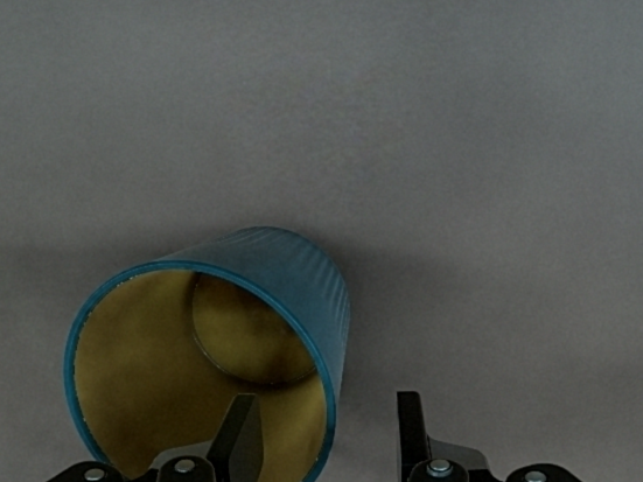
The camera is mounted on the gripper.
Prompt: How far is it from point (375, 223) over to point (467, 97)? (in mm)
Response: 62

Prompt: For this image, determine the depth of point (523, 334). (in mm)
Response: 245

Prompt: Using depth, how far is point (523, 334) from point (544, 479)? (in mm)
Response: 145

Prompt: How much farther than point (544, 479) is point (161, 333) from the camera? (in mm)
Response: 122

Prompt: I'd like the distance from the camera to point (475, 378). (in mm)
Response: 251

Prompt: In the actual world, point (161, 333) is how far from point (636, 200)? (in mm)
Response: 195

Prompt: How far into the scene is point (467, 97), counting from the camera? (in mm)
Response: 232

Prompt: Depth estimate for point (636, 200), please. (in mm)
Response: 228

